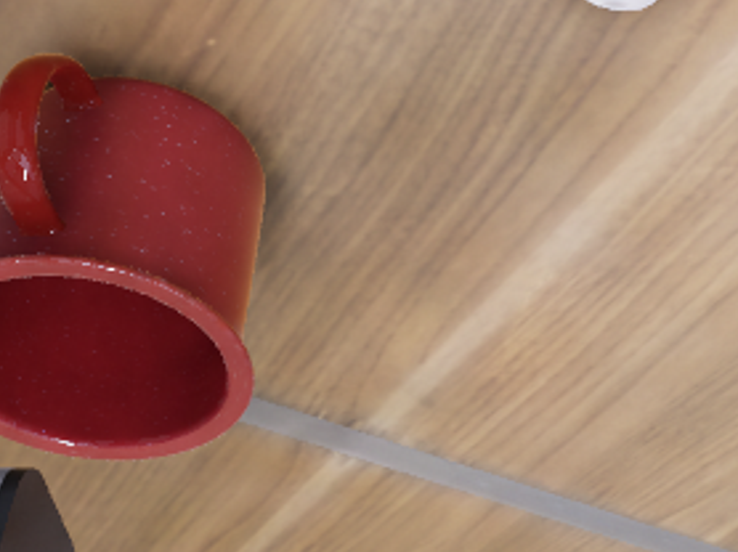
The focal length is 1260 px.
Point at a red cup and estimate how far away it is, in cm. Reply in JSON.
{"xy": [147, 362], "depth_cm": 38.8}
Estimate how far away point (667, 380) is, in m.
0.479
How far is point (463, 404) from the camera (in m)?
0.491
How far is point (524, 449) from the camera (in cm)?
51.4
